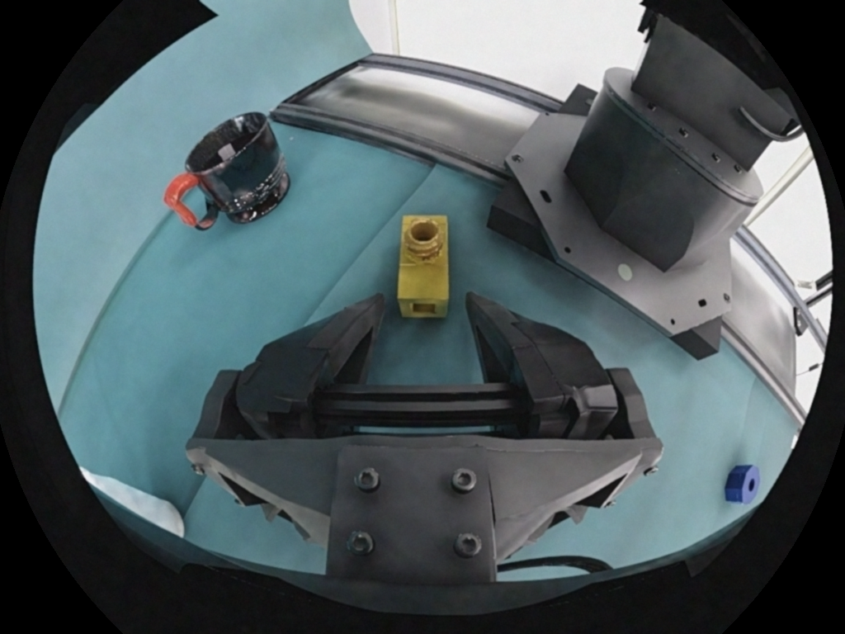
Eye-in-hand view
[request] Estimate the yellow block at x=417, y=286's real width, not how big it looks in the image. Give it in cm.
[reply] 2.6
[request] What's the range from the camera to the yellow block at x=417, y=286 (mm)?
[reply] 154
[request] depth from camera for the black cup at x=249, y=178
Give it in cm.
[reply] 17.3
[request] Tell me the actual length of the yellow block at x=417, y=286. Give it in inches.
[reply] 2.2
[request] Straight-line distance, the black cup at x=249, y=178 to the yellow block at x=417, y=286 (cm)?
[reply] 14.7
